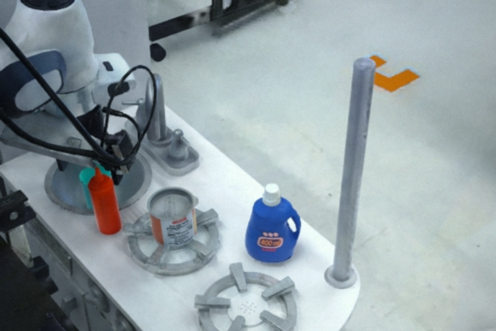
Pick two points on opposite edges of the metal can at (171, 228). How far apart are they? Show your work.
Physical size ≈ 6.3 cm
Edges: (152, 231), (196, 225)
Size in pixels = √((196 − 152)² + (231 − 225)²) = 44 px
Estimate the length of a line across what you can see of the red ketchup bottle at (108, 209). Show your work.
Physical size ≈ 3.4 cm
Edges: (94, 213), (118, 207)
Size in pixels = √((118 − 94)² + (213 − 207)²) = 25 px
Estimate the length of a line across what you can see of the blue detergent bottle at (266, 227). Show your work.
Physical size ≈ 7.4 cm
Edges: (248, 222), (298, 236)
Size in pixels = √((298 − 248)² + (236 − 222)²) = 52 px
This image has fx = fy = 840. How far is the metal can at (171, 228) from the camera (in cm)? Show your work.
Depth = focal length × physical size / size in pixels = 840 × 6.3 / 44 = 120.3 cm
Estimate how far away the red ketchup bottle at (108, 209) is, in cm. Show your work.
Depth = focal length × physical size / size in pixels = 840 × 3.4 / 25 = 114.2 cm
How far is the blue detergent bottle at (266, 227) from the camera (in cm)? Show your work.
Depth = focal length × physical size / size in pixels = 840 × 7.4 / 52 = 119.5 cm
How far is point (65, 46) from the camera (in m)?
1.05
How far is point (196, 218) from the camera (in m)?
1.22
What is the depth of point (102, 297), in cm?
119.1
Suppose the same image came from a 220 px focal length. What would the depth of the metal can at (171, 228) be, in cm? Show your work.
Depth = focal length × physical size / size in pixels = 220 × 6.3 / 44 = 31.5 cm
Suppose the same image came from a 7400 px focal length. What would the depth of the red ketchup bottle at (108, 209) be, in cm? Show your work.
Depth = focal length × physical size / size in pixels = 7400 × 3.4 / 25 = 1006.4 cm
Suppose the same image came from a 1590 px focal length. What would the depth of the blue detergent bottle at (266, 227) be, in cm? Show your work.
Depth = focal length × physical size / size in pixels = 1590 × 7.4 / 52 = 226.3 cm
